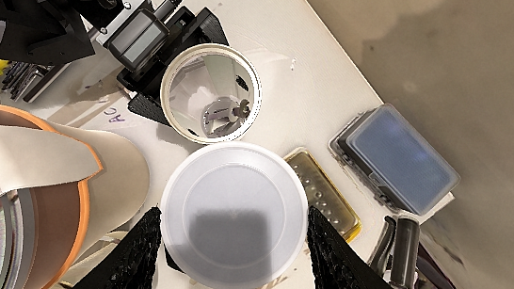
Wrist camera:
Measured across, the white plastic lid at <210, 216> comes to 88 mm.
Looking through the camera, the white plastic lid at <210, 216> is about 120 mm away.
